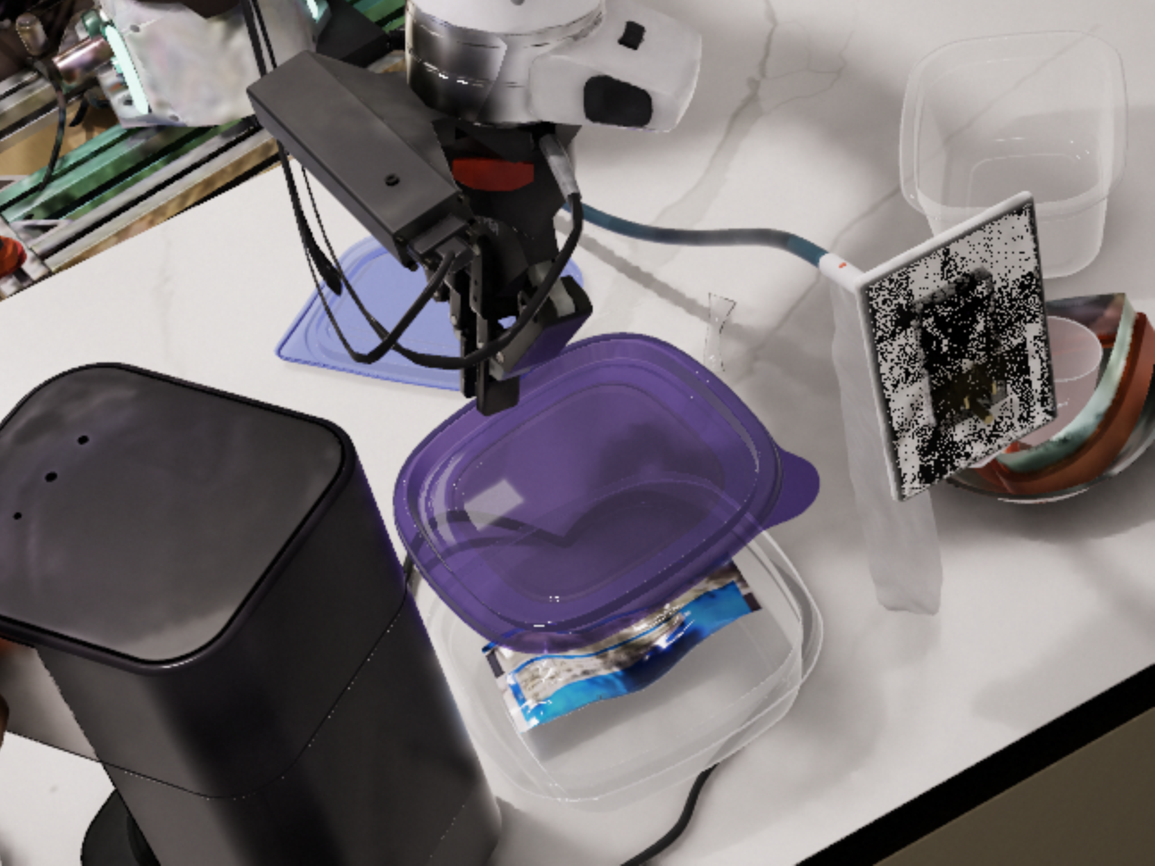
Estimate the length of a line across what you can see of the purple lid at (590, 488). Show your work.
Real size ≈ 17.1 cm
Endpoints: (435, 594), (733, 391)
Apparent size = √((733 − 435)² + (594 − 391)²) = 361 px
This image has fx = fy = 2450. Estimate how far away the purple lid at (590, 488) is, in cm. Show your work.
Depth = focal length × real size / apparent size = 2450 × 17.1 / 361 = 116.1 cm
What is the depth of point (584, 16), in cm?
105.8
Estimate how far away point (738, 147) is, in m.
1.45
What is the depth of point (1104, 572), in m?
1.16
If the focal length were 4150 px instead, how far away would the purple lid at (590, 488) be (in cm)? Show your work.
Depth = focal length × real size / apparent size = 4150 × 17.1 / 361 = 196.6 cm
